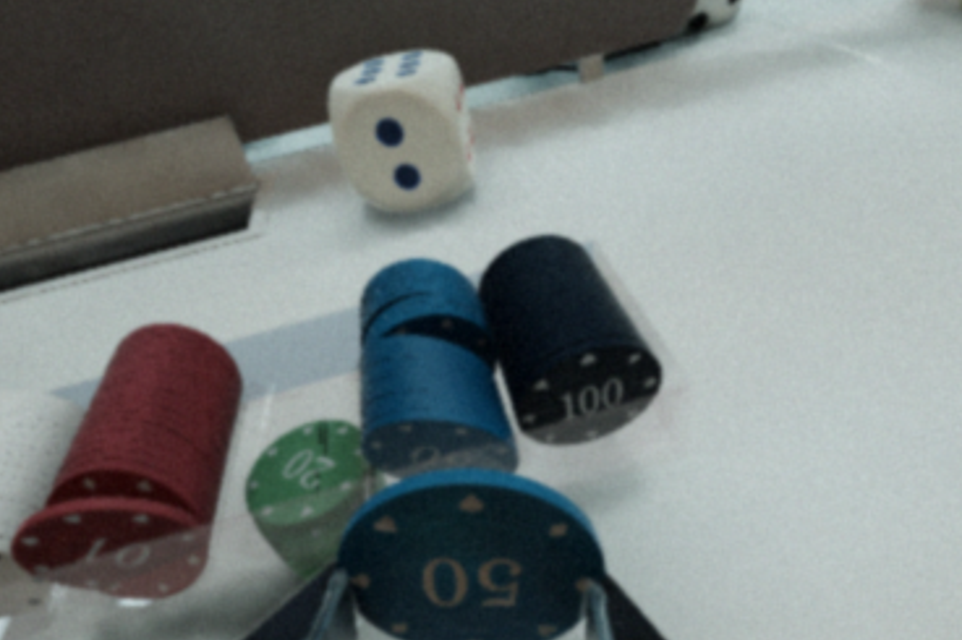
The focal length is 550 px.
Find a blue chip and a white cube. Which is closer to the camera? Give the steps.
Blue chip: pixel (529, 589), depth ≈ 8.1 cm
White cube: pixel (411, 113), depth ≈ 34.0 cm
Depths: 8.1 < 34.0
Closer: blue chip
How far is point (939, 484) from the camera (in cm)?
18.5
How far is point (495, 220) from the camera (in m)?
0.363
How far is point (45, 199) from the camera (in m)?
0.448
